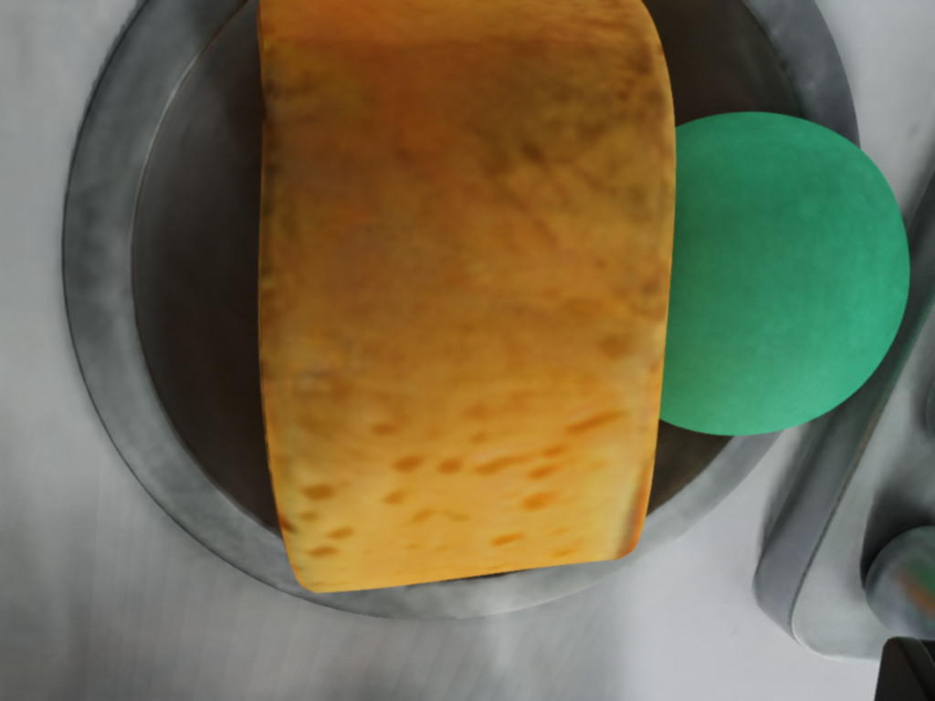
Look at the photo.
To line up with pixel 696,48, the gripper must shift right.
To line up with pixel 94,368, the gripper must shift left.
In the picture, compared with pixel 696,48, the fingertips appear lower.
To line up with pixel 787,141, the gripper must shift right.
